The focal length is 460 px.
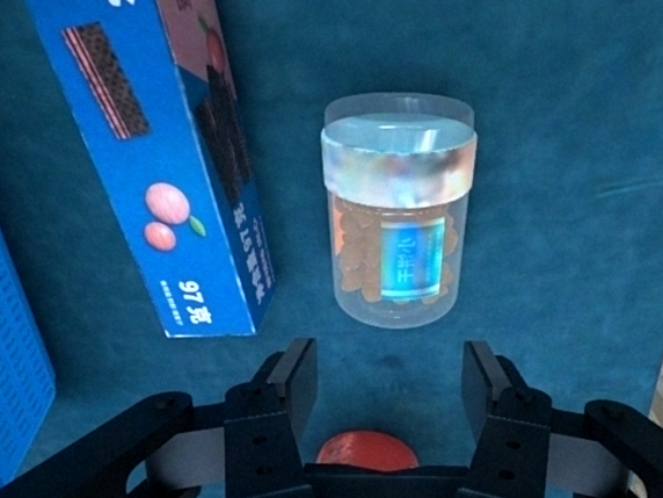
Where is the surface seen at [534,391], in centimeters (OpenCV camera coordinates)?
(4.9, 3.4, 10.1)

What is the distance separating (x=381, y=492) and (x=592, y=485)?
2.16 inches

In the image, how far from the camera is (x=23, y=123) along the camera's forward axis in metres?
0.279

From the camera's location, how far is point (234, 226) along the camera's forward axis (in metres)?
0.235

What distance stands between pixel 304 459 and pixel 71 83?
1.009 feet

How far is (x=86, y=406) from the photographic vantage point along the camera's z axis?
388 mm

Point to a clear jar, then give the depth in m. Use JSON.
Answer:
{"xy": [393, 271], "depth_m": 0.200}

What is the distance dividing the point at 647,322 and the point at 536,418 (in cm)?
22.8

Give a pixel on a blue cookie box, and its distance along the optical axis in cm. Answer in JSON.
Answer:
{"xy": [143, 85], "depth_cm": 20.0}

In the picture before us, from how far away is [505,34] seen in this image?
210 mm

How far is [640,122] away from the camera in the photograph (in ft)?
0.699

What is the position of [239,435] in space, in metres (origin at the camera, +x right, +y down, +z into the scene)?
(-0.016, 0.034, 0.083)

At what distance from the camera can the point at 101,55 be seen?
7.77 inches

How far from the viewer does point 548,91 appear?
0.216 metres

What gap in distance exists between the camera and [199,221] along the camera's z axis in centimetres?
22.4

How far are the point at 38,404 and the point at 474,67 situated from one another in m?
0.353

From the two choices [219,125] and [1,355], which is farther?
[1,355]
